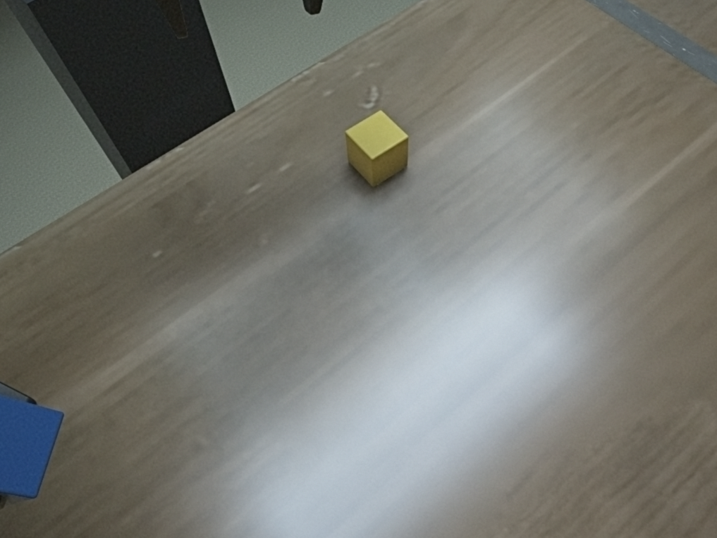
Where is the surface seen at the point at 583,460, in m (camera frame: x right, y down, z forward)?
(0.106, 0.090, 0.279)

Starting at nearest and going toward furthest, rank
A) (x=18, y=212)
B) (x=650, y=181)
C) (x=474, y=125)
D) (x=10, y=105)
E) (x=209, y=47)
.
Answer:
(x=650, y=181) → (x=474, y=125) → (x=209, y=47) → (x=18, y=212) → (x=10, y=105)

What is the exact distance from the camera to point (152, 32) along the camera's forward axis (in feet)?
1.84

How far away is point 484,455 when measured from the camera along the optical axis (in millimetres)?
283

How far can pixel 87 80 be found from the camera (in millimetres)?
547

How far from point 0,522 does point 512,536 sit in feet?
0.78

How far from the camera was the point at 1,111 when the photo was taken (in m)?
1.44

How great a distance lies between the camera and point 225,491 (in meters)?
0.28

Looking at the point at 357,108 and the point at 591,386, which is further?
the point at 357,108

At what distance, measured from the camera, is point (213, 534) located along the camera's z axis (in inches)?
10.70

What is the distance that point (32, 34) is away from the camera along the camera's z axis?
1.885 feet

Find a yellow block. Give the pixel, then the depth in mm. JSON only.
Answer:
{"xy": [377, 156], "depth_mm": 339}

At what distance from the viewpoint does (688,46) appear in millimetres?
404

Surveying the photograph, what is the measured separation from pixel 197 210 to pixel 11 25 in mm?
1616

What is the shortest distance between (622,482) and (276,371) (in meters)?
0.17

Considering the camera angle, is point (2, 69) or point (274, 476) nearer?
point (274, 476)

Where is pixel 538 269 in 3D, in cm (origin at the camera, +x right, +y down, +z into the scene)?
(10.0, 0.0, 32.9)

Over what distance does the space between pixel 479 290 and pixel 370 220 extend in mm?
76
